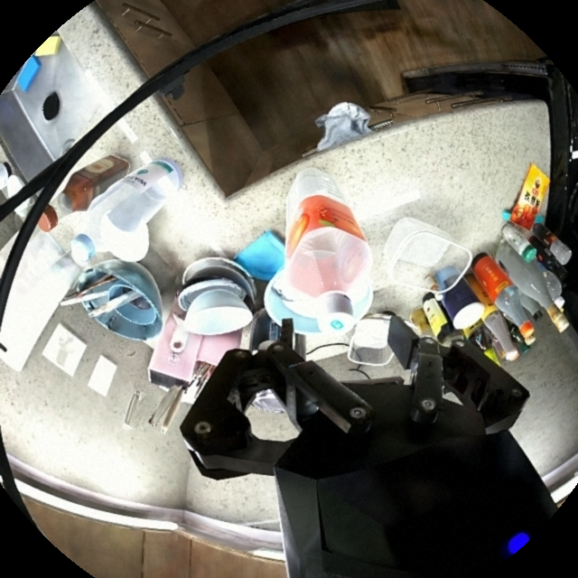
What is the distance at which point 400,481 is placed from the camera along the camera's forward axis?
31 millimetres

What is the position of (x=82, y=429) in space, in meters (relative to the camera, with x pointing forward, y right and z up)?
(0.425, -0.599, -0.408)

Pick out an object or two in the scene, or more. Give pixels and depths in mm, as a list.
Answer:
- water bottle (161, 182): 315 mm
- plastic bottle (322, 269): 205 mm

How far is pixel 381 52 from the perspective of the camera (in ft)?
2.26

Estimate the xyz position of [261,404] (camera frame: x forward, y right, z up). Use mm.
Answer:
(498, -62, -261)

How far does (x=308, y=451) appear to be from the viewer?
6.1 cm

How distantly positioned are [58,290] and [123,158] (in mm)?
439

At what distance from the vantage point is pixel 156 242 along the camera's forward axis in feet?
1.60

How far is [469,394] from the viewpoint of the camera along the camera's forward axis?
3.56 inches

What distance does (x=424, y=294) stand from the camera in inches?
23.23

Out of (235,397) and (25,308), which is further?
(25,308)

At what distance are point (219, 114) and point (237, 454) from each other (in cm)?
86.1

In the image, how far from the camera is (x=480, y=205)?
0.40 m

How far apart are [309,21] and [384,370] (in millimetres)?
1500

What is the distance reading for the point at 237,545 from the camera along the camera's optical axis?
15.25 inches

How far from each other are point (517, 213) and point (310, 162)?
1.723ft

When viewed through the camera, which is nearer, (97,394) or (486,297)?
(486,297)
